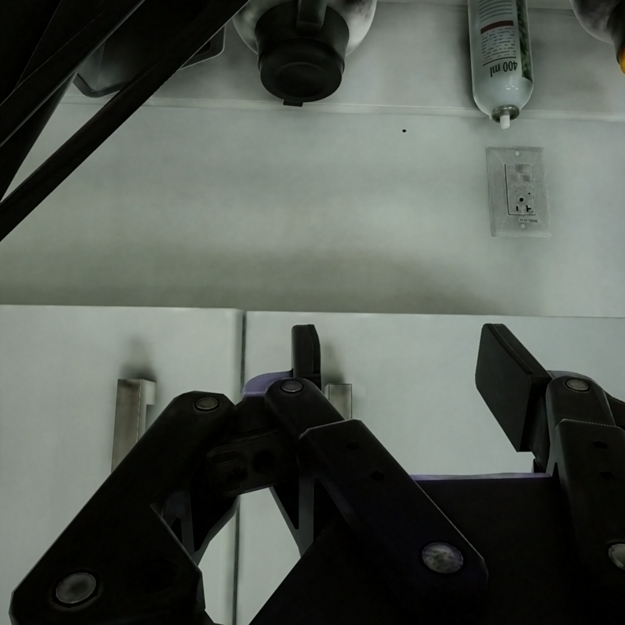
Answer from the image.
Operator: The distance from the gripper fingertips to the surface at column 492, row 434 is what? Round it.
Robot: 16 centimetres
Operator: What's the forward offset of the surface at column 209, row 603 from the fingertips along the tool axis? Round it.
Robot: 5 centimetres
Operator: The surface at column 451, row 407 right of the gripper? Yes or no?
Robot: yes
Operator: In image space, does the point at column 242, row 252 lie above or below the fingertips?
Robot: above
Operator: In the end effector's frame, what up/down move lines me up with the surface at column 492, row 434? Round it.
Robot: down: 10 centimetres
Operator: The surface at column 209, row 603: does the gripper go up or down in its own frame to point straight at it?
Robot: down
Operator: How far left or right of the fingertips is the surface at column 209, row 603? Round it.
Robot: left: 8 centimetres
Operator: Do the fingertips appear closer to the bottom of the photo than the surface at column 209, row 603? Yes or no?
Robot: no
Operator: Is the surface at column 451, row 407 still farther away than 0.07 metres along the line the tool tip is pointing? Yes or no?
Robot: yes
